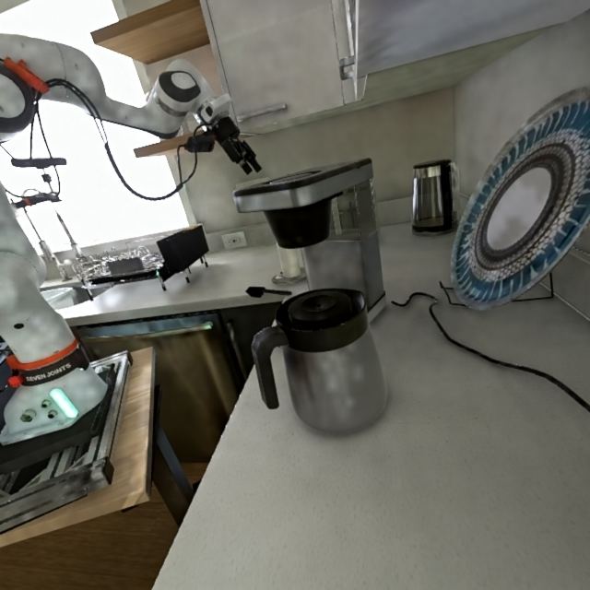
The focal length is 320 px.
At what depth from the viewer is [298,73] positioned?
1.04 metres

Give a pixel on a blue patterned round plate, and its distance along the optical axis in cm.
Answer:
[489,258], 68.6 cm

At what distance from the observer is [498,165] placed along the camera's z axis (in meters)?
0.78

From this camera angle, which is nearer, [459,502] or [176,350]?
[459,502]

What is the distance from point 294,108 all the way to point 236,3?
1.107 feet

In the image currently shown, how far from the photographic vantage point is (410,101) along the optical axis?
1.29 meters

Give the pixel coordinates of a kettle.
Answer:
(435,188)

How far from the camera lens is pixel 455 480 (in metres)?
0.37

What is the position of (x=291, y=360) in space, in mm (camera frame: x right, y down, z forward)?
(-5, 93, 454)

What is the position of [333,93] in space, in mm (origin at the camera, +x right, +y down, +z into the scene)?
(125, -658, 1050)

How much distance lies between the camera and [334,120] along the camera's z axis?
136.4cm

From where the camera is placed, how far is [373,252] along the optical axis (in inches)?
27.67

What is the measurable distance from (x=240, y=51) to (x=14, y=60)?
0.67 meters

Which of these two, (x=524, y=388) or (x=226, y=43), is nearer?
(x=524, y=388)

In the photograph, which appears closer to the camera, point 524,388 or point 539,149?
point 524,388

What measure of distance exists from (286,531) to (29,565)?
168.2cm

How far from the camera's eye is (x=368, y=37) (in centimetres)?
41.8

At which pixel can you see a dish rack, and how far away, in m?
[133,271], 1.269 m

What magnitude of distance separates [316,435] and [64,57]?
0.85 m

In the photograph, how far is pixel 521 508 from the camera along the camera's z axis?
0.33 metres

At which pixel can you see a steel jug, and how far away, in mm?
(344, 381), 434 mm
